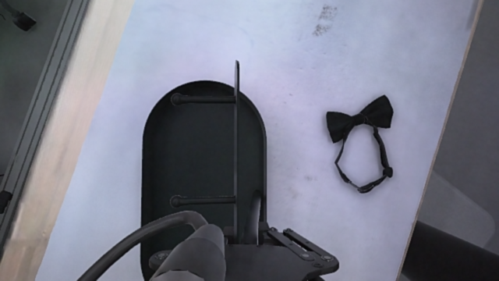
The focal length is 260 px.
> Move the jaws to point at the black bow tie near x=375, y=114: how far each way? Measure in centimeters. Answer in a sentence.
Aligning the claw with the black bow tie in the tool frame takes 18.6 centimetres to the right and 11.5 centimetres up.
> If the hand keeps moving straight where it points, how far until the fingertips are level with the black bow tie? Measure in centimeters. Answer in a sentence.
For the fingertips to be even with the black bow tie, the arm must advance 17.6 centimetres.
